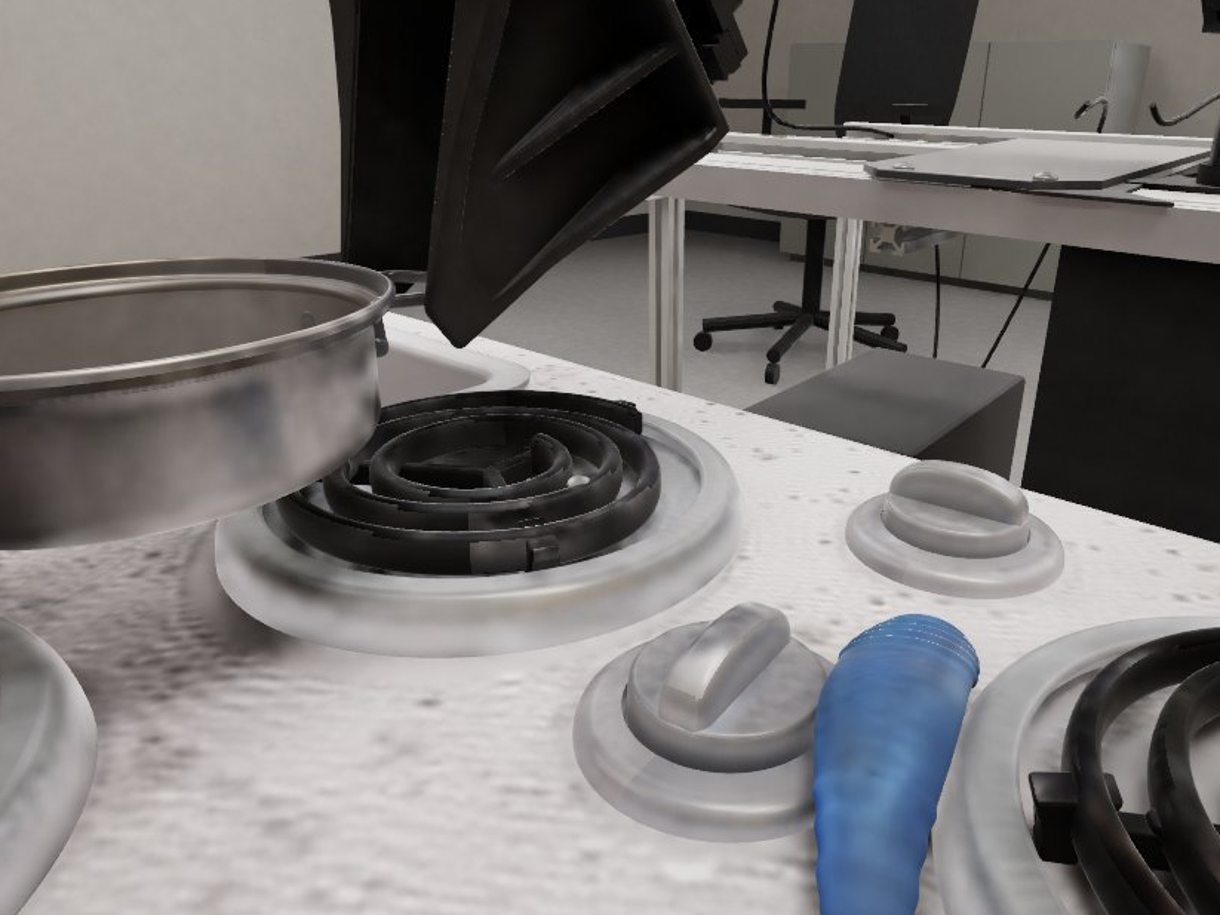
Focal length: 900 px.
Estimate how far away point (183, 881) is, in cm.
13.0
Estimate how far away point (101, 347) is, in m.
0.204
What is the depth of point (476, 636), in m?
0.181
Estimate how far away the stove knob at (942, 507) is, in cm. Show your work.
True size: about 3.5 cm
Edge pixels: (886, 496), (1028, 524)
Size in pixels = sqrt((1028 - 886)^2 + (524 - 496)^2) = 145 px
Depth = focal length * true size / size in pixels = 900 * 3.5 / 145 = 21.7 cm
